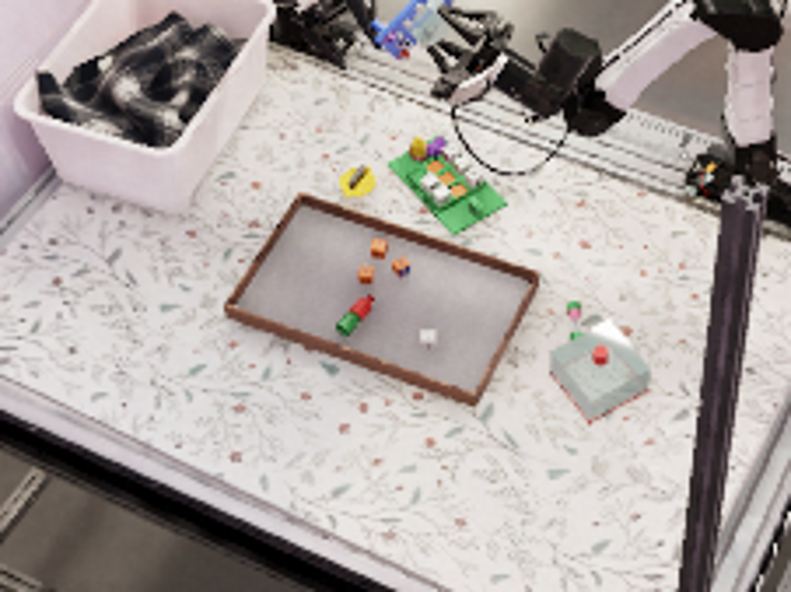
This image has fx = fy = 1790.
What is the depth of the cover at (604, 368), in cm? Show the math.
True span ~ 11.2 cm
Endpoints: (564, 391), (636, 350)
Span in the image = sqrt((636 - 564)**2 + (391 - 350)**2) = 83 px
Depth = focal length * true span / span in the image = 1790 * 11.2 / 83 = 241.5 cm
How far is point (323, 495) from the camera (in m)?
2.33
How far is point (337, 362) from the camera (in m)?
2.48
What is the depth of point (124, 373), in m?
2.47
